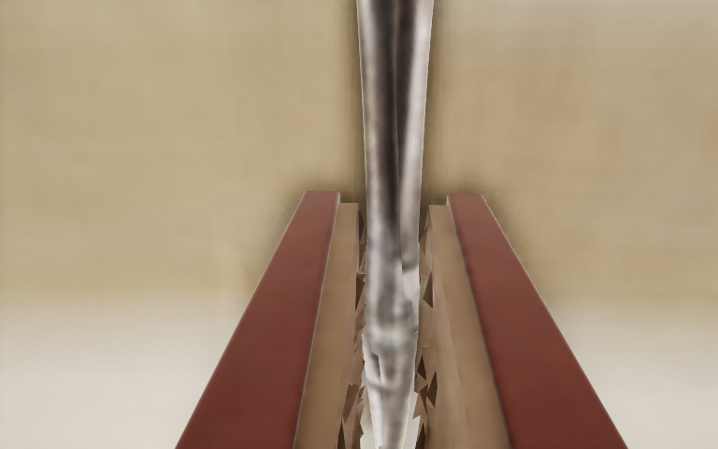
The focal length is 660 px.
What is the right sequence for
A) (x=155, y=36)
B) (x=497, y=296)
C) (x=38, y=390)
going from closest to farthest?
(x=497, y=296) < (x=155, y=36) < (x=38, y=390)

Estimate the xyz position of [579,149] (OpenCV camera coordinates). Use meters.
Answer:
(0.025, -0.008, 0.074)

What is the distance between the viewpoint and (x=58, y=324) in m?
0.087

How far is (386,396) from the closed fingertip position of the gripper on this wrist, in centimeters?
1.1

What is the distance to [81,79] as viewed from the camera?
0.072 meters

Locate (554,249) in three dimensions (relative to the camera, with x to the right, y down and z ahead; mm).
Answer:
(24, 3, 80)

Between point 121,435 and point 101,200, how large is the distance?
3.8 centimetres

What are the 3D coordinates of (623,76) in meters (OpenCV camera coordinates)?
(0.028, -0.016, 0.070)

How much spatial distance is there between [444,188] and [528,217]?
0.011 meters

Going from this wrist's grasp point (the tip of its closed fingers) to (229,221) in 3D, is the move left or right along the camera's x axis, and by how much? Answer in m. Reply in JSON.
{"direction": "left", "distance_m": 0.019}

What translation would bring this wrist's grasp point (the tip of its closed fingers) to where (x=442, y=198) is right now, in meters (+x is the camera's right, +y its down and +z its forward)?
(0.006, -0.011, 0.007)

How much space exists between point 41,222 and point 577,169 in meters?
0.064

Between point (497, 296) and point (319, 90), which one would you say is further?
point (319, 90)

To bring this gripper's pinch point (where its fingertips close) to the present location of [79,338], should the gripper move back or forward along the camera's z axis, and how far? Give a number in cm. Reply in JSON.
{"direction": "forward", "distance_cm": 1.8}

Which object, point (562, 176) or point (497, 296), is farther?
point (562, 176)

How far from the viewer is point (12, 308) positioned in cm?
8.6

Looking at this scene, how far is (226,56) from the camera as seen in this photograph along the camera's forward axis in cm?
7.1

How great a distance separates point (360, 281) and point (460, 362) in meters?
0.015

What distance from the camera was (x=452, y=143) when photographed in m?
0.074

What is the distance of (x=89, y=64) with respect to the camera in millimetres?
71

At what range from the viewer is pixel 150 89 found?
2.85 inches

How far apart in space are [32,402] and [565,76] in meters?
0.083

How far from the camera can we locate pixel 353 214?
6.2 centimetres

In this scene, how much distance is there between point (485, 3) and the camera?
6.7 cm

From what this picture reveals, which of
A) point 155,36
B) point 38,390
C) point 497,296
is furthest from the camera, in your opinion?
point 38,390
